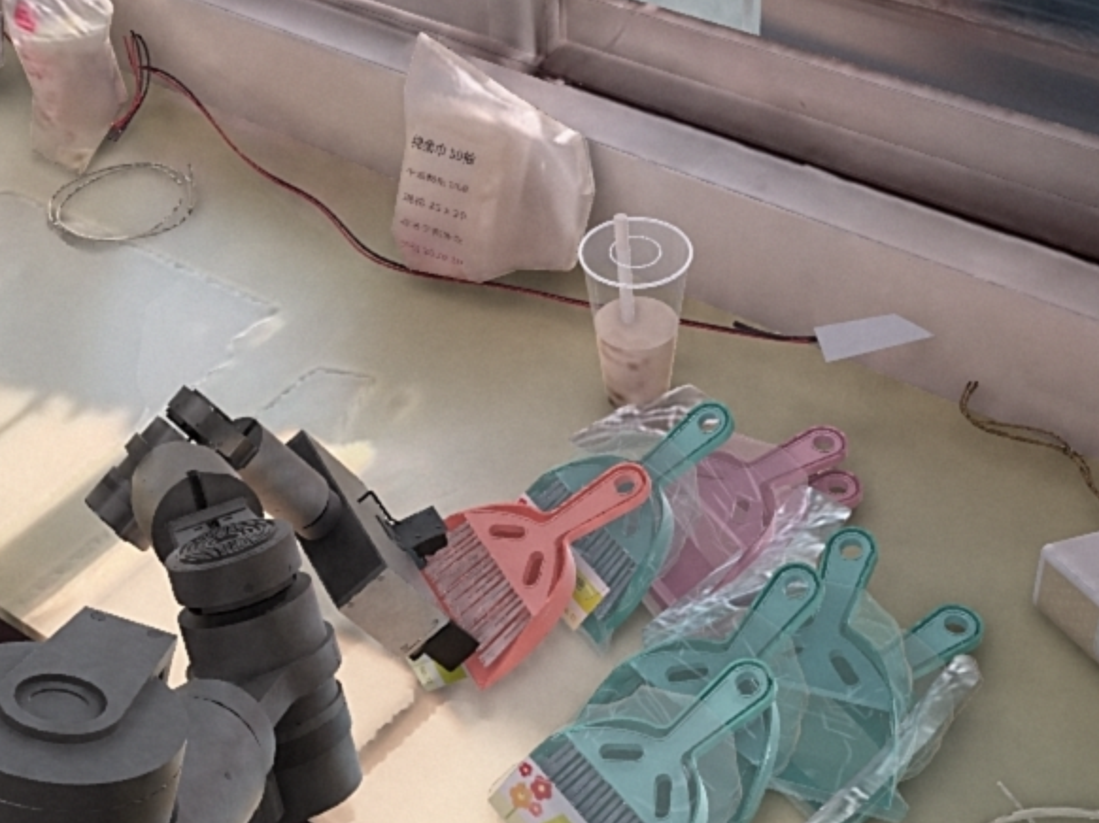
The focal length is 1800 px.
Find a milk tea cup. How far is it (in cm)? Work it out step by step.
Pixel: (658, 259)
Edge pixels: (593, 319), (681, 301)
Size in pixels = sqrt((681 - 593)^2 + (319 - 301)^2) = 90 px
True size: about 7.2 cm
Depth = focal length * true size / size in pixels = 1800 * 7.2 / 90 = 144.0 cm
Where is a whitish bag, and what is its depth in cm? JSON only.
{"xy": [510, 184], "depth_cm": 160.8}
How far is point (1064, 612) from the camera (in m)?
1.272
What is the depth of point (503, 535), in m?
1.370
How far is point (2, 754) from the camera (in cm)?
54.0
